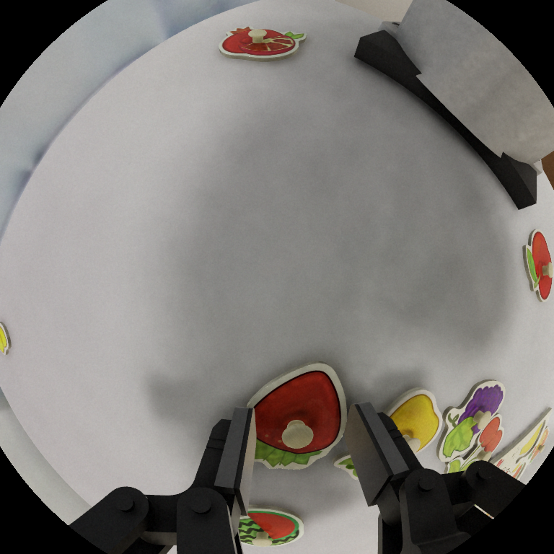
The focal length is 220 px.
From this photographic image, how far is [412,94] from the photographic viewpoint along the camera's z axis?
0.327 feet

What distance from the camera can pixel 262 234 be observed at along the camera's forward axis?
9.2cm

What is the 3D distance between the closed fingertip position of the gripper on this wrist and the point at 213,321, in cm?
5.8

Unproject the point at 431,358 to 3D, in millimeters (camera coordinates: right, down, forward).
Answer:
(78, 41, 89)

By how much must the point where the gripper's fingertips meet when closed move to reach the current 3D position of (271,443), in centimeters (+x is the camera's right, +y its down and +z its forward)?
(-1.3, 1.8, 1.3)

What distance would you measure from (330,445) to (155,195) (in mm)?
146

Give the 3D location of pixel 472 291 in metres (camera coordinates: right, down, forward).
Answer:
(0.110, 0.008, 0.092)

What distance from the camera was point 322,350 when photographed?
0.089m

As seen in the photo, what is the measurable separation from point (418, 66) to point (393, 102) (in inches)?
1.48

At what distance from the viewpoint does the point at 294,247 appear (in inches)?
3.61

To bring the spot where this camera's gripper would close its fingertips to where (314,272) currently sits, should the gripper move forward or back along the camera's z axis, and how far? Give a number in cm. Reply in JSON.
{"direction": "forward", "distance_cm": 2.2}

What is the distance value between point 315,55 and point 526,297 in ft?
0.776

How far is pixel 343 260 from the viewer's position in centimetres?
9.2

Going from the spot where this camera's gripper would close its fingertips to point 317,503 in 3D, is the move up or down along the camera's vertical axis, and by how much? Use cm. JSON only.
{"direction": "down", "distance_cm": 7.7}

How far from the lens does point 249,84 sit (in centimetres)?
9.8

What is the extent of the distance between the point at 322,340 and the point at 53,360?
167 mm

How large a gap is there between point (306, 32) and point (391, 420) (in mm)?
259

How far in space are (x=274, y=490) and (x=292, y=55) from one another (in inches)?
10.66

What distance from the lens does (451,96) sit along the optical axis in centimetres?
7.3

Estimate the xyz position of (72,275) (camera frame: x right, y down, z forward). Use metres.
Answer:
(-0.117, -0.001, 0.090)

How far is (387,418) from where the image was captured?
0.211ft

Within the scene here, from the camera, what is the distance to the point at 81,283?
90 millimetres
